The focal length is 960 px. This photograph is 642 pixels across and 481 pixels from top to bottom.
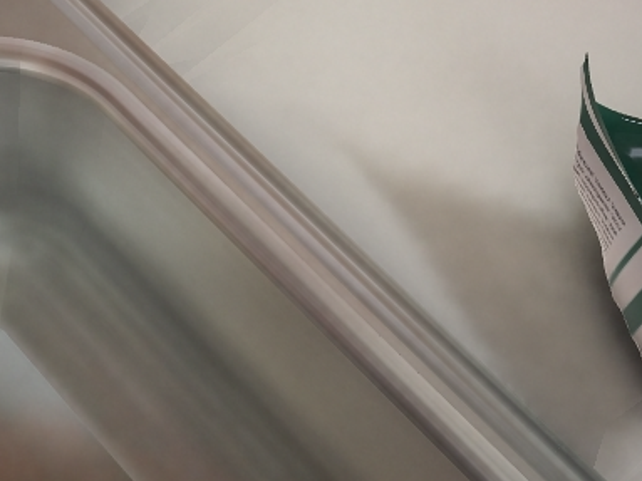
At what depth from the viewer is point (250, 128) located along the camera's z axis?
35.9 centimetres

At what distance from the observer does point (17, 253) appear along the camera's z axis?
41.5 centimetres

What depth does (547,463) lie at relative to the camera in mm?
306

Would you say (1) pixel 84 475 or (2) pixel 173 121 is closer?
(2) pixel 173 121

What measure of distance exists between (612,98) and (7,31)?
0.256 meters

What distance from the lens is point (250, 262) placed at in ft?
1.093

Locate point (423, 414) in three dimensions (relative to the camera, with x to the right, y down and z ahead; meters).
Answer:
(0.033, 0.055, 0.308)

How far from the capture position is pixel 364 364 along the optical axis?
1.036 feet

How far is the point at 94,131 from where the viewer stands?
364 mm

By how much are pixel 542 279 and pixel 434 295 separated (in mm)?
45

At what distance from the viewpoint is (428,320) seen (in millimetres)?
326

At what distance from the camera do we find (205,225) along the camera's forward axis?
0.342 metres

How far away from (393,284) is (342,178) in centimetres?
4.8

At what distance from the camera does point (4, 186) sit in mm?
402

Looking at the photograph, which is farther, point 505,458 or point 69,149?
point 69,149

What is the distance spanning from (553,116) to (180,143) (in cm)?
16.4

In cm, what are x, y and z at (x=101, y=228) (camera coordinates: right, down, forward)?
(-9.1, -0.5, 39.7)

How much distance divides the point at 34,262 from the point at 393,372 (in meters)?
0.184

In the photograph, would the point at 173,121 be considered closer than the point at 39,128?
Yes

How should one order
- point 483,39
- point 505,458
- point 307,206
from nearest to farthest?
point 505,458
point 307,206
point 483,39

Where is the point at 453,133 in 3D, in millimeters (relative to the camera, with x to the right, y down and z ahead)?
(53, -43, 386)

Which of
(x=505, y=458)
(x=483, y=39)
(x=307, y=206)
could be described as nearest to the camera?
(x=505, y=458)

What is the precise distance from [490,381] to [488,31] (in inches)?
7.12
